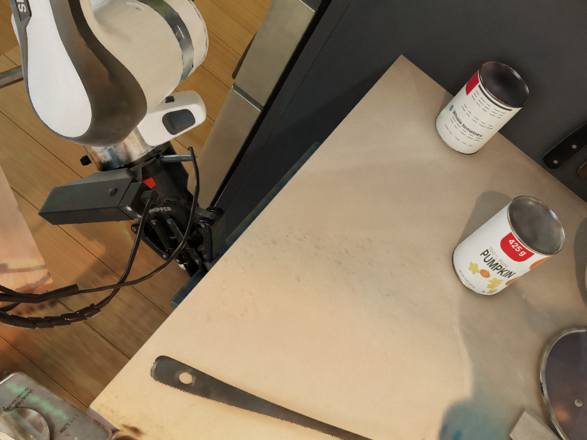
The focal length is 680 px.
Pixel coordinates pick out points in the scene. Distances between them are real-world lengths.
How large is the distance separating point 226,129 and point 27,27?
0.809m

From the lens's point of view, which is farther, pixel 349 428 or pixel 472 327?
pixel 472 327

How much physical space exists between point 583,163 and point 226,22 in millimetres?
1523

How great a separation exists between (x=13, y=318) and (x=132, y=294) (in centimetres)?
116.7

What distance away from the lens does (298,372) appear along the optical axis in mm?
674

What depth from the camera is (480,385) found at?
2.464 feet

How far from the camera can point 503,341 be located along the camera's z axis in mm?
795

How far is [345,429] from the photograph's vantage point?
662 mm

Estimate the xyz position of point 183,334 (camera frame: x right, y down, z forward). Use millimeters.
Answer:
(-105, 109, 648)

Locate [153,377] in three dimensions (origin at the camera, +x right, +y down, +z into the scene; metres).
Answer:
(-0.127, 0.142, 0.614)

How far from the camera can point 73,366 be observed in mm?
1482

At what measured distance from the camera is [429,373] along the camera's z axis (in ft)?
2.404

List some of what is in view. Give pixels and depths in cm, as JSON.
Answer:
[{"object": "knife", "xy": [575, 141], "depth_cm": 91.6}, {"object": "pumpkin can", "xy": [519, 239], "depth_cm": 72.9}, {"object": "tomato can", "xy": [505, 97], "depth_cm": 86.3}, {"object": "metal utensil", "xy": [214, 392], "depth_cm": 62.5}]

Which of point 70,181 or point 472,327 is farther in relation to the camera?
point 70,181

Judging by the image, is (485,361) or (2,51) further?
(2,51)

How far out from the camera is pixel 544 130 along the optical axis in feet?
3.124

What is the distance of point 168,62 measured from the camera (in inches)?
22.80

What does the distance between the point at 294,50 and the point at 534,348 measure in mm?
603
